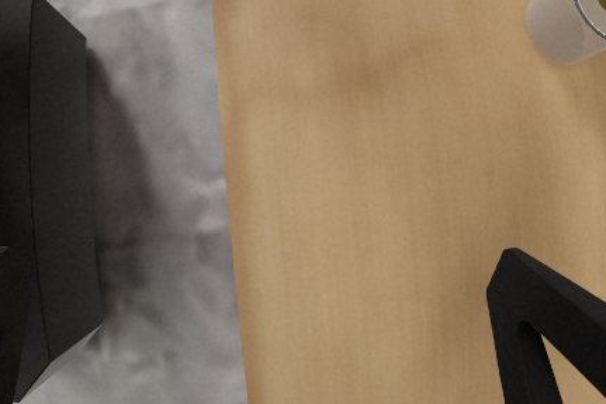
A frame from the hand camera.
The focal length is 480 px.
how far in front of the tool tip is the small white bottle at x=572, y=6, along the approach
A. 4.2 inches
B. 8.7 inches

B.

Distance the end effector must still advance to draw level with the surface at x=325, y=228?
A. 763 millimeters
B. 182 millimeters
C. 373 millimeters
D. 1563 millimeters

B.

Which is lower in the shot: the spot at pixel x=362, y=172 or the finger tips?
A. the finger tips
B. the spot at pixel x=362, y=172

A.

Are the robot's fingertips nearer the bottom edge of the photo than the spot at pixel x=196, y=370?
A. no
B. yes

A.

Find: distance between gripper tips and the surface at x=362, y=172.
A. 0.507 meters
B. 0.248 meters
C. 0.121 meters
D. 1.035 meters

B.

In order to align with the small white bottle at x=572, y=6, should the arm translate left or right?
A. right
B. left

A.

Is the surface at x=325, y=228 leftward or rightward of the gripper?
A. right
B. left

A.

